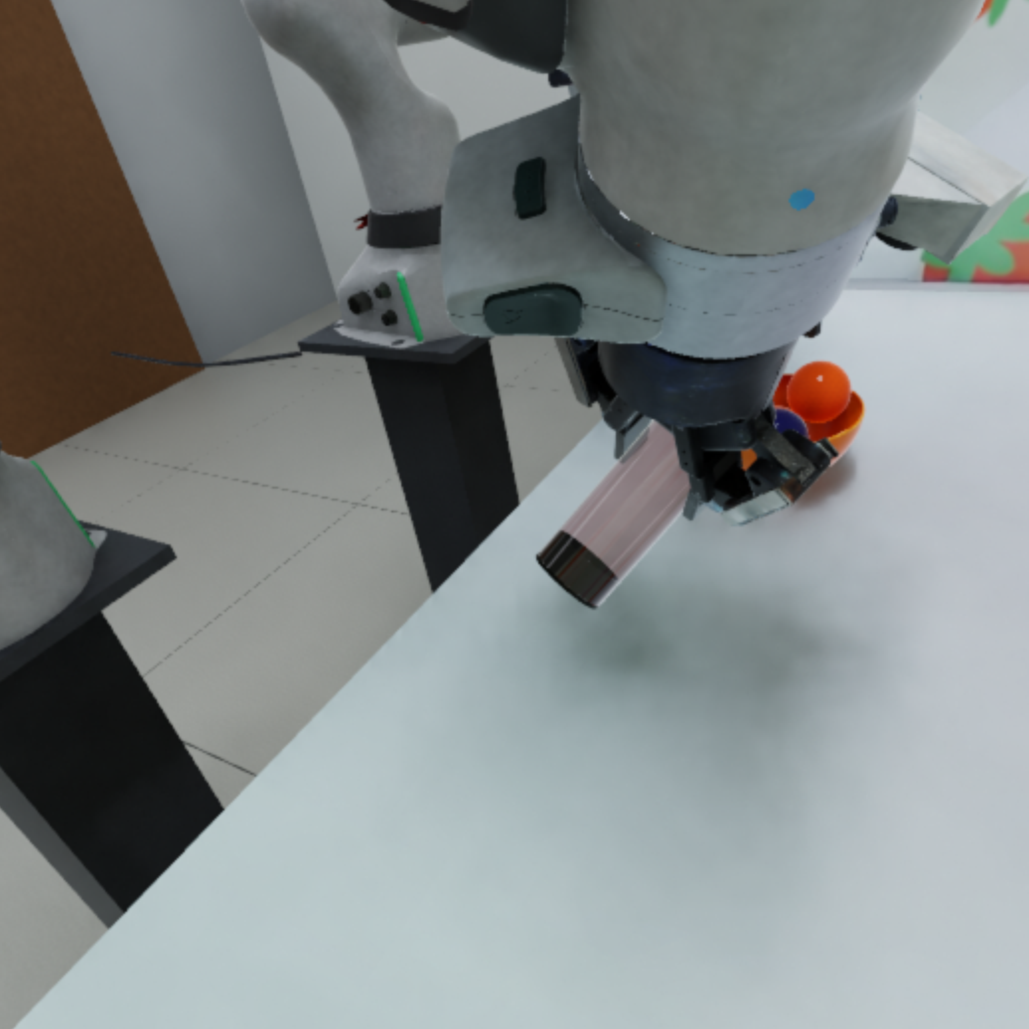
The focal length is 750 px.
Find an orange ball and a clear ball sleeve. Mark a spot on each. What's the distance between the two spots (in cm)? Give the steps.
Orange ball: at (815, 398), depth ≈ 50.7 cm
Clear ball sleeve: at (642, 511), depth ≈ 39.0 cm
Offset across the image ≈ 15.5 cm
Depth offset = 50.7 - 39.0 = 11.7 cm
Straight-line distance = sqrt(offset across the image^2 + depth offset^2) = sqrt(15.5^2 + 11.7^2) = 19.4 cm
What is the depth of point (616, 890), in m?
0.306
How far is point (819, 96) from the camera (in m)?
0.147
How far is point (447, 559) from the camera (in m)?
1.066
